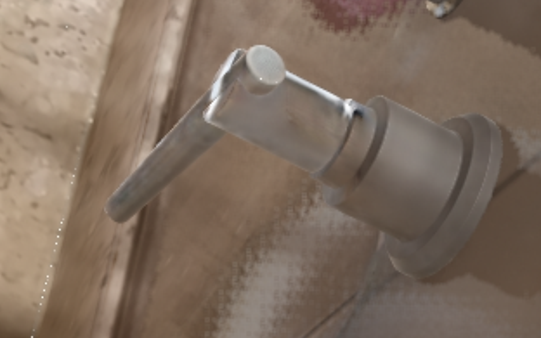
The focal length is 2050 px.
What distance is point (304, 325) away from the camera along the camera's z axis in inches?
25.11

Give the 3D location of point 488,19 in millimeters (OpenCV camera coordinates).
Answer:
(65, -45, 614)

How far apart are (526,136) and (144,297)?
271mm

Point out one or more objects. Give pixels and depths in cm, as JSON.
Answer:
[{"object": "chrome tap lever", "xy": [248, 103], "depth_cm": 54.9}]

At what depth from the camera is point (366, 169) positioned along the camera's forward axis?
55.7 cm

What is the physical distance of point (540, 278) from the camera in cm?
51.4

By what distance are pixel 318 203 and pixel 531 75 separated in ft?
0.402

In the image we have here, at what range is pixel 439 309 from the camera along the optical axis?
558mm

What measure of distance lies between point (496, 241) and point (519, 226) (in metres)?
0.010

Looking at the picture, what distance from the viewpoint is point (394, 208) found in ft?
1.844

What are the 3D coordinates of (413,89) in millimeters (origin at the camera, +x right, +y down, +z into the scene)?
(45, -25, 643)

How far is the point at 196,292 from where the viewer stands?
2.433 feet

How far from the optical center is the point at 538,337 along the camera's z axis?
1.647 ft

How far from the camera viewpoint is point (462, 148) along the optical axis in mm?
569
